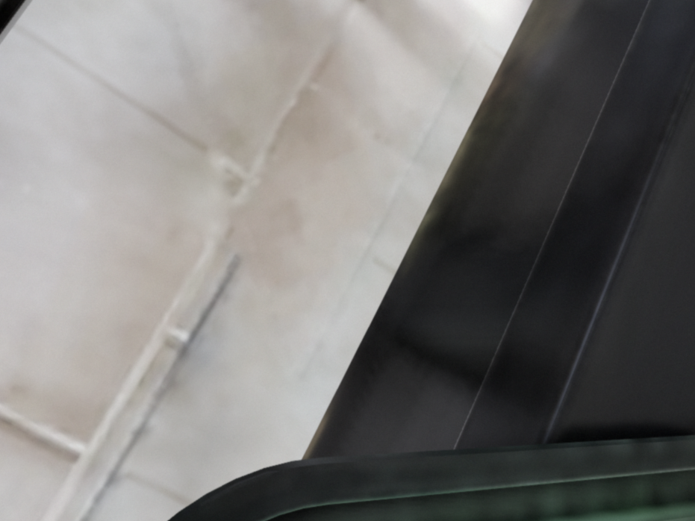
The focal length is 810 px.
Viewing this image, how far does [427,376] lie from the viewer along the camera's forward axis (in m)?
0.147

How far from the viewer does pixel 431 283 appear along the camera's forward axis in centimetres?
16.8

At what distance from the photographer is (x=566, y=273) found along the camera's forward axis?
0.099m

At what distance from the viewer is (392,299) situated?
181 mm

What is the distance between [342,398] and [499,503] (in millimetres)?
100

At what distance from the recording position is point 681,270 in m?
0.095

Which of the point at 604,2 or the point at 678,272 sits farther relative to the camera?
the point at 604,2

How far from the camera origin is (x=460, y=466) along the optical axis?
0.224 ft

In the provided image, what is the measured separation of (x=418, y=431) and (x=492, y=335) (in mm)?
21

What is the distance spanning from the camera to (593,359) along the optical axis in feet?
0.289

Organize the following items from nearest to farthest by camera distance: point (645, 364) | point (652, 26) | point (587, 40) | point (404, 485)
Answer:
point (404, 485), point (645, 364), point (652, 26), point (587, 40)

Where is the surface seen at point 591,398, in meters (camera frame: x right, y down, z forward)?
(0.027, 0.015, 0.088)

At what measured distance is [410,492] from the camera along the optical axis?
0.217 feet

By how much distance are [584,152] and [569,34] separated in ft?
0.251

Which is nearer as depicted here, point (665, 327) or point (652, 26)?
point (665, 327)

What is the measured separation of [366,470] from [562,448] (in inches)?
0.82

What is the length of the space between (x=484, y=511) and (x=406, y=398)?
0.074 meters

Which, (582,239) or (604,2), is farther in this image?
(604,2)

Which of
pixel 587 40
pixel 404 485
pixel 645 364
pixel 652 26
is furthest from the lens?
pixel 587 40

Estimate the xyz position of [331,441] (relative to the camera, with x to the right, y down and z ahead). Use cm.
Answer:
(-0.3, 3.7, 16.7)

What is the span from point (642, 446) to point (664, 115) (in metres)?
0.043

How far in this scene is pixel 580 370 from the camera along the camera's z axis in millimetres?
87

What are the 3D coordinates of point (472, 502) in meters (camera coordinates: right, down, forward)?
(0.012, 0.022, 0.074)
